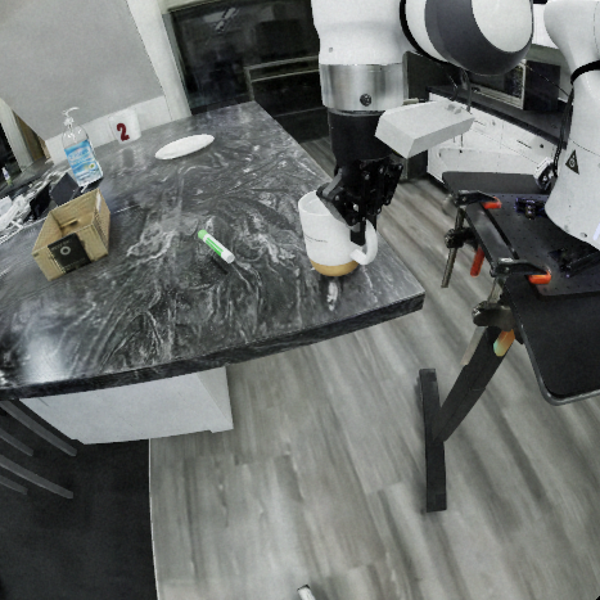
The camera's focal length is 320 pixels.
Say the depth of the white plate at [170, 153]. about 41.7 inches
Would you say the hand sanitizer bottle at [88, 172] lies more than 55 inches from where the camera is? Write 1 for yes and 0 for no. 0
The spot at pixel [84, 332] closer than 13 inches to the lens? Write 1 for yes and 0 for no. 0
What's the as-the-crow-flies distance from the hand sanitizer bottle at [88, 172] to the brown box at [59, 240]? about 24.4 inches
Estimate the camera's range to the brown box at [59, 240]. about 21.2 inches
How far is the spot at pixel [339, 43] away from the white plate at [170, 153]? about 40.7 inches
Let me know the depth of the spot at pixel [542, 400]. about 46.8 inches
